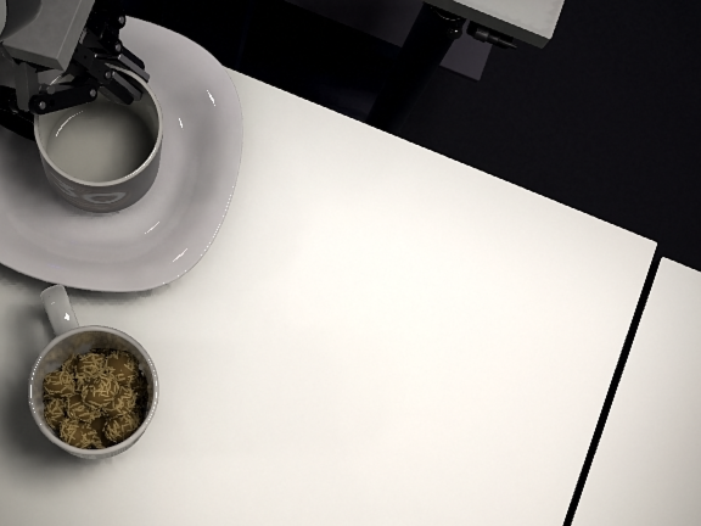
how far away is pixel (79, 295) from the camera in this shot
A rough figure will do.
111 centimeters
how far away is pixel (335, 227) from the camera in this shot
A rough figure will do.
115 centimeters
how far away is pixel (638, 402) from the camera in this shot
A rough figure will do.
116 centimeters
how far away is pixel (456, 398) from the camera in this shot
A rough figure will do.
114 centimeters
how far away is pixel (99, 424) from the camera in this shot
A rough figure will do.
106 centimeters
